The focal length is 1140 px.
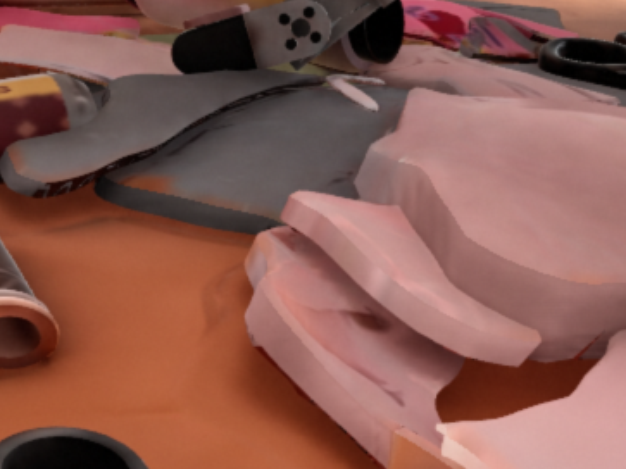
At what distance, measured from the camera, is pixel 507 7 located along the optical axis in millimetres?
531

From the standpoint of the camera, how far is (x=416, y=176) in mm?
283

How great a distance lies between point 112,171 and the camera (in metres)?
0.317

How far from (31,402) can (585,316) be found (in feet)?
0.368

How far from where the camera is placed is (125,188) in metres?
0.310

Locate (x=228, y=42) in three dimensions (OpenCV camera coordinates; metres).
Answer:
(-0.028, -0.063, 0.371)

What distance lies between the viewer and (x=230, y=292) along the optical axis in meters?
0.275

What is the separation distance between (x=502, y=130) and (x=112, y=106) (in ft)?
0.371

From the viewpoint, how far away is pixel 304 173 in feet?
1.035

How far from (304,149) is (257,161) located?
0.015m

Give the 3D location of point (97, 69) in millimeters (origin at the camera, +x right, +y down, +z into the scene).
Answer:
(-76, -58, 397)

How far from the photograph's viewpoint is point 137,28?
1.525ft

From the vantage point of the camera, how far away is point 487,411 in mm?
239

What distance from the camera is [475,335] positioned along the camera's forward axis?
229mm

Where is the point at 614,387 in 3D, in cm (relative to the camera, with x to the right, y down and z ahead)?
(5.5, 2.7, 21.2)
